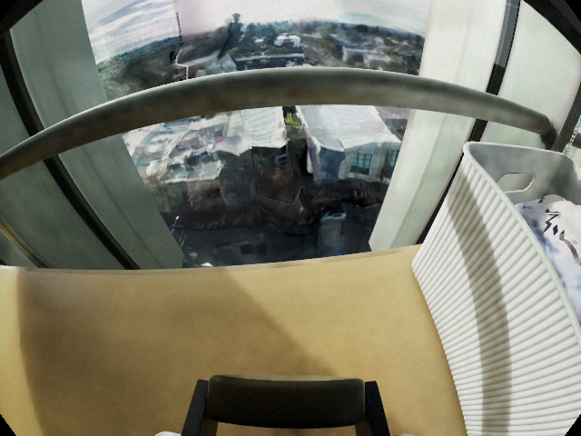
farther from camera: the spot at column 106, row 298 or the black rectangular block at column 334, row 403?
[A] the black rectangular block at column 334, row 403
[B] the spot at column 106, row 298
[B]
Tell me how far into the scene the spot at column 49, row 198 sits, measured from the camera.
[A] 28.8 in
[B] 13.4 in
[B]
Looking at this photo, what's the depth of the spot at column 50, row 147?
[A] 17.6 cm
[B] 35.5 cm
[A]
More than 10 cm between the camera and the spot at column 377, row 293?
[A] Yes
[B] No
[A]
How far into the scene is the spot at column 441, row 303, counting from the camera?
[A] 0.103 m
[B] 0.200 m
[B]
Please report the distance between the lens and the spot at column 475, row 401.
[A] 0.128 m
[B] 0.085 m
[A]
